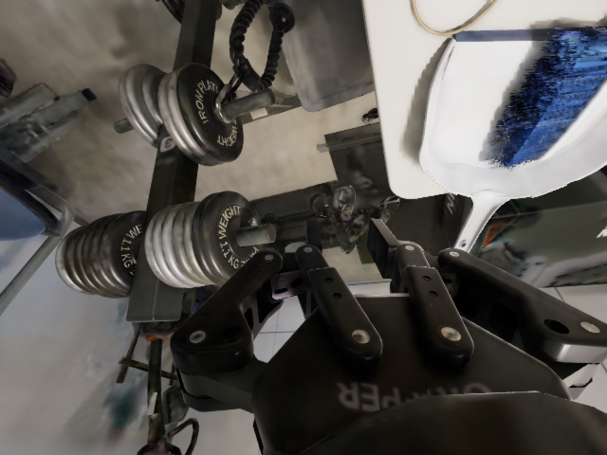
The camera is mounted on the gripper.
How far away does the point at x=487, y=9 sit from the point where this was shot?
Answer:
271 mm
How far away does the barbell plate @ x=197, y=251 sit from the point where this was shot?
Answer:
300 mm
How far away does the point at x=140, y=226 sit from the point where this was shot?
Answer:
402 mm
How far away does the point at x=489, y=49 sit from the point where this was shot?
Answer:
295 mm
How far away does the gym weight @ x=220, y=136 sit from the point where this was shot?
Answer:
453 mm
